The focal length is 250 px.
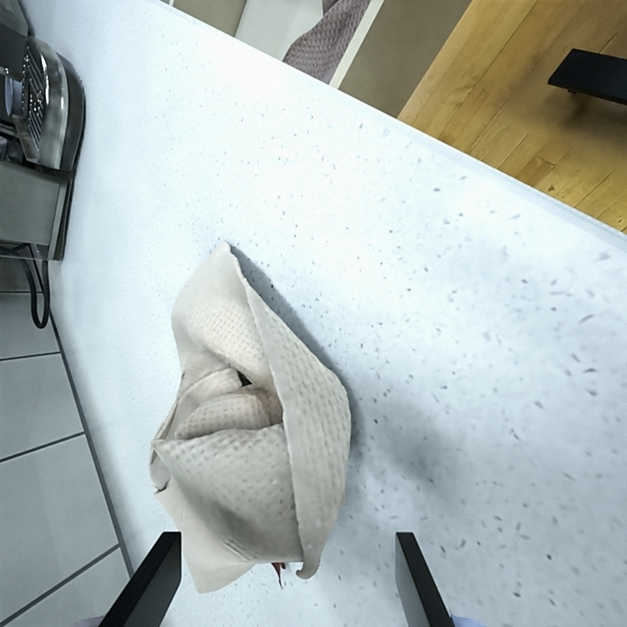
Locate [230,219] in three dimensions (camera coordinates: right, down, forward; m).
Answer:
(-0.068, -0.077, 0.205)

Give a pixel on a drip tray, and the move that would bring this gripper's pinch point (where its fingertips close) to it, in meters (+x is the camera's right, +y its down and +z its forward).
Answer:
(40, 136), offset (-0.400, -0.361, 0.263)

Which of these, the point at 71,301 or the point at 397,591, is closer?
the point at 397,591

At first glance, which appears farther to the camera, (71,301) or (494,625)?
(71,301)

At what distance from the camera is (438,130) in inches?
33.93

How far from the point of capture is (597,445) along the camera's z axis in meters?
0.093

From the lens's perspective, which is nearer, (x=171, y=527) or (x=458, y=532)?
(x=458, y=532)

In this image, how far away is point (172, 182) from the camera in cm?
25.5

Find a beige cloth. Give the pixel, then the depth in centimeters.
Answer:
(269, 469), 11.1 centimeters

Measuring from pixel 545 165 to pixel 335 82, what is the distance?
0.837 m

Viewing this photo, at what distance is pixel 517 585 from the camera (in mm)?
109

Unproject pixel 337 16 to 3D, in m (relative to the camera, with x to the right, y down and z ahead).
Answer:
(0.025, -0.311, 0.263)

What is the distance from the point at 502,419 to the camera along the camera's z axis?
109mm

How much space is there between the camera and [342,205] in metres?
0.147

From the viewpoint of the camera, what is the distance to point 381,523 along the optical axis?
0.144 m

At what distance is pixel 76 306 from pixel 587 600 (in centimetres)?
68.4

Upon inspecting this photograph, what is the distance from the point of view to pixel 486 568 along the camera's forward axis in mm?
115

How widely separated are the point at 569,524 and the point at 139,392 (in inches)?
15.88

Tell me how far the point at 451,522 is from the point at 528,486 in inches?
1.63
